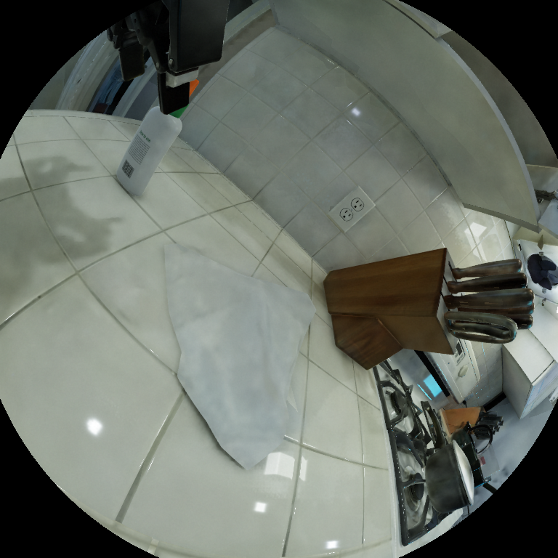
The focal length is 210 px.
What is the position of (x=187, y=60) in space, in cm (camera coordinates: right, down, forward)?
(-4.3, -10.3, 5.2)

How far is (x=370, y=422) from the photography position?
9.19 inches

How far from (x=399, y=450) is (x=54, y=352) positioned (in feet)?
1.747

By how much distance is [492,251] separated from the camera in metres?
0.436

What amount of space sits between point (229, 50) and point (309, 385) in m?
0.792

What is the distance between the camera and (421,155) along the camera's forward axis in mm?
386

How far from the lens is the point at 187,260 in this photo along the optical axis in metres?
0.193

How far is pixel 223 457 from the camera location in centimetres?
9.6

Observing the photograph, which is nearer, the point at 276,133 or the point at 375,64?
the point at 375,64

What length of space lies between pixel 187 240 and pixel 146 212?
5.9 cm

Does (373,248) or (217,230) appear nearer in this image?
(217,230)

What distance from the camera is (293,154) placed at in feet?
1.476

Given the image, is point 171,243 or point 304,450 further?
point 171,243

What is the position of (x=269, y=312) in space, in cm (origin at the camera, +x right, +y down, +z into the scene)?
(-1.0, 3.5, 21.5)

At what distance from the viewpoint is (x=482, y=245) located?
1.446 ft

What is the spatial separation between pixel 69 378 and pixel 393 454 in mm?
417

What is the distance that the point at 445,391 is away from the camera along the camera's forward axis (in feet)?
2.099
